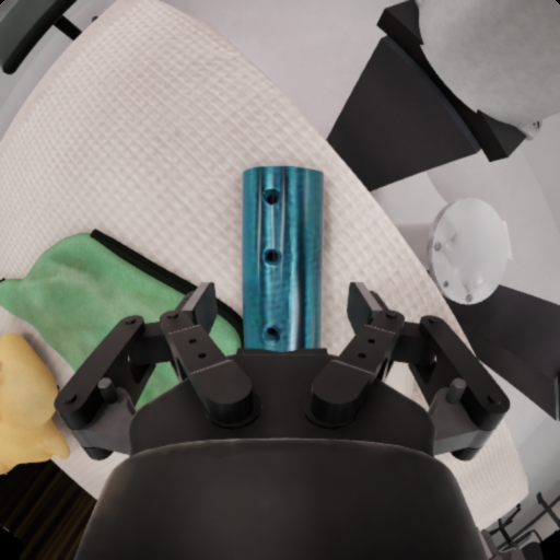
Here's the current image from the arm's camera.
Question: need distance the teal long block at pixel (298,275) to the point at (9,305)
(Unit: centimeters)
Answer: 32.2cm

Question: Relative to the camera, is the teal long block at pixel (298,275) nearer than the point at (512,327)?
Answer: yes

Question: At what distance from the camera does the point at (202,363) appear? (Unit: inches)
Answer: 2.9in

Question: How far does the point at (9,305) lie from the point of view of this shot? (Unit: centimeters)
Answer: 19.7cm

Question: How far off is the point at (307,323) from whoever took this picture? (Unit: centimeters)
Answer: 18.4cm

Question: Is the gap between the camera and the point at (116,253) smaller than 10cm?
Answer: no

